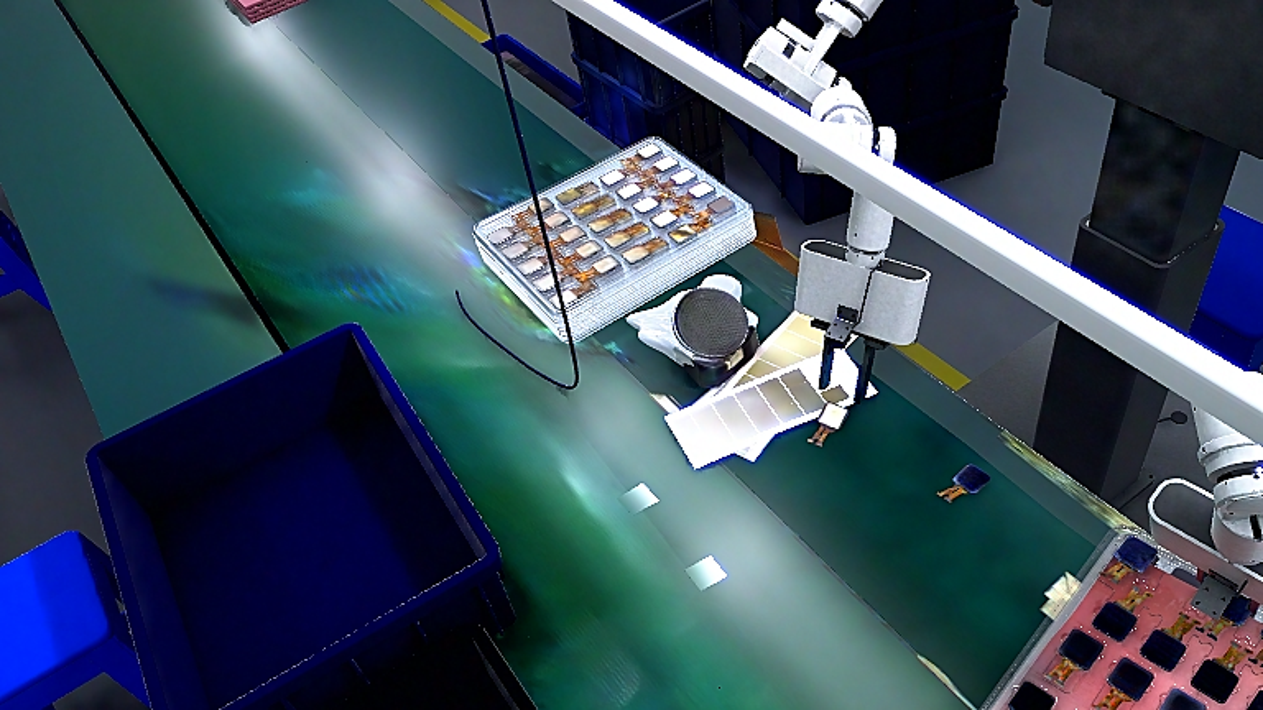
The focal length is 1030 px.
| true width of the dark cylinder | 0.5 ft |
| nearer to lens (the sticker sheet at pixel (729, 433) / the tray at pixel (633, 202)) | the sticker sheet |
